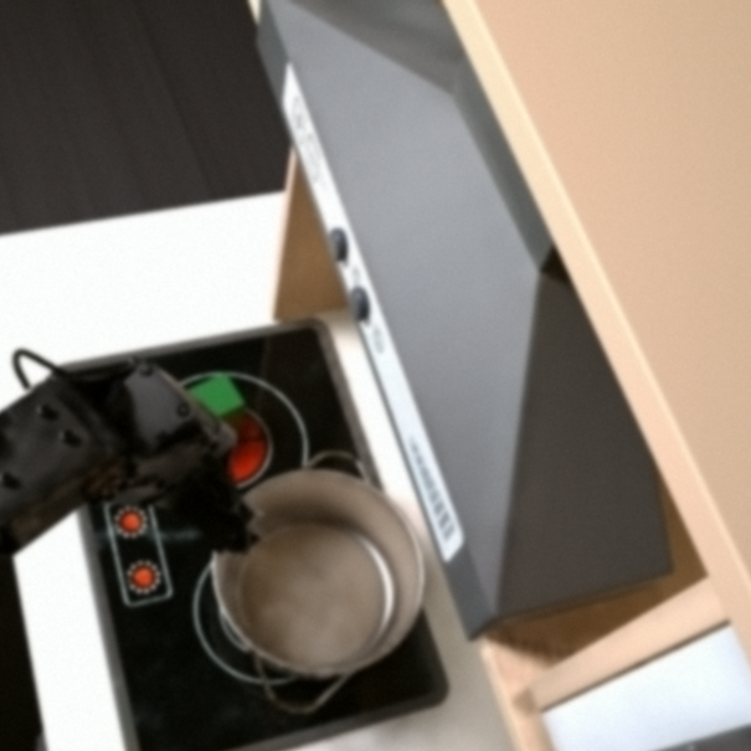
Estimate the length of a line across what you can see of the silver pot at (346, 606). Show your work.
Physical size ≈ 12.1 cm
Edge pixels: (267, 480), (369, 664)
Size in pixels = sqrt((369 - 267)^2 + (664 - 480)^2) = 210 px
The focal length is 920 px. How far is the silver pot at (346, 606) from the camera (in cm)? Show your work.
Distance = focal length * physical size / size in pixels = 920 * 12.1 / 210 = 53.0 cm
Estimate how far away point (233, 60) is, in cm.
150.2
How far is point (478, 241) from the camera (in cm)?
30.2
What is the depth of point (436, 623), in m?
0.577
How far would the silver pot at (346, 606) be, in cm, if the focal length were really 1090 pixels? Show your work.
Distance = focal length * physical size / size in pixels = 1090 * 12.1 / 210 = 62.8 cm
